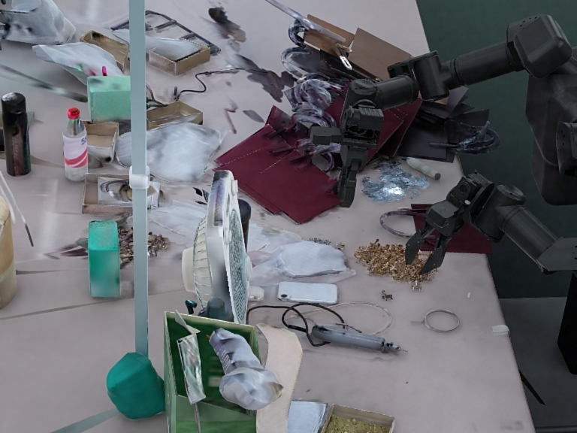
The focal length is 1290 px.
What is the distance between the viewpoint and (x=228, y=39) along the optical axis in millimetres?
4318

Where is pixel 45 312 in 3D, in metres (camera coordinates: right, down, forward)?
(-0.581, 0.229, 3.080)

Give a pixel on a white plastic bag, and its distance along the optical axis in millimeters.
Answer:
(179, 152), 3653 millimeters

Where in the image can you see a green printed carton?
(206, 377)

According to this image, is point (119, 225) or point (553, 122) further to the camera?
point (119, 225)

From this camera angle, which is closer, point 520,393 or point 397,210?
point 520,393

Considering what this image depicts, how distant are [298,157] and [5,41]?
1.207m

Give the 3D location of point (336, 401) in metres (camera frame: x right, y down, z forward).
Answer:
(0.108, 0.413, 2.870)

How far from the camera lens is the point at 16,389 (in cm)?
285.3

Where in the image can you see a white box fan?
(228, 272)

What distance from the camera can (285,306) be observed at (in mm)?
3070

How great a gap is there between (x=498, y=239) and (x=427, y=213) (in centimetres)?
18.1

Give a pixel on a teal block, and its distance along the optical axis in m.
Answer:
(105, 234), 3.101 m

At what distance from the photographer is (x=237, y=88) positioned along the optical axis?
404.1 cm

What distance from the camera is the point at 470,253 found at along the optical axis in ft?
11.040

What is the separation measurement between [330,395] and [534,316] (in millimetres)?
1148

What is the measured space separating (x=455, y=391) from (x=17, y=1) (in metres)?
2.090

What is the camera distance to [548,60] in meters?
3.048

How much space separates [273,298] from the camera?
3.166m

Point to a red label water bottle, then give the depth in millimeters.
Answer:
[74, 144], 3482 millimeters

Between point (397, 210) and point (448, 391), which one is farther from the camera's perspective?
point (397, 210)

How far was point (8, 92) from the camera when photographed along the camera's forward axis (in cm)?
395.0
